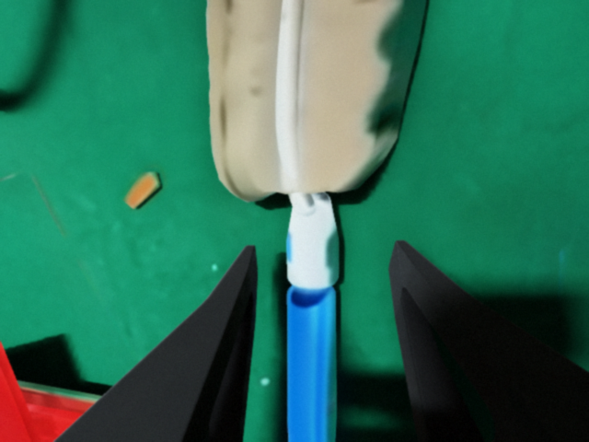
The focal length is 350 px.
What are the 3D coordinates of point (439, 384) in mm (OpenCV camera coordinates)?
(39, 44, 95)

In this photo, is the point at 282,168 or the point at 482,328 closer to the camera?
the point at 482,328

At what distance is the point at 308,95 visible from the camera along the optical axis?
4.08 inches

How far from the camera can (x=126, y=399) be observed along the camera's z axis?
0.056m

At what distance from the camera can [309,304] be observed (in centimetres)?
13.3

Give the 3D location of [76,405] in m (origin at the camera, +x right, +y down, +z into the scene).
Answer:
(-0.087, 0.074, 0.141)

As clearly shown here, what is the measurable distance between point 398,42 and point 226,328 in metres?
0.096

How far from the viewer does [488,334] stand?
0.067m

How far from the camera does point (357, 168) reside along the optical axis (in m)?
0.113

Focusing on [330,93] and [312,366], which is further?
[312,366]

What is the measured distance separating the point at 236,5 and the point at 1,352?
138 mm

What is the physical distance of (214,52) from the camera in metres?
0.108

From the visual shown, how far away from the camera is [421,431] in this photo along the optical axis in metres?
0.095

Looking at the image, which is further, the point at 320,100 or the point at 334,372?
the point at 334,372

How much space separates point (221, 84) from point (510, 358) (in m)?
0.102

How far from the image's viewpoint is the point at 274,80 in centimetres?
10.3

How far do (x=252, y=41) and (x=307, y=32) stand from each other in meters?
0.016
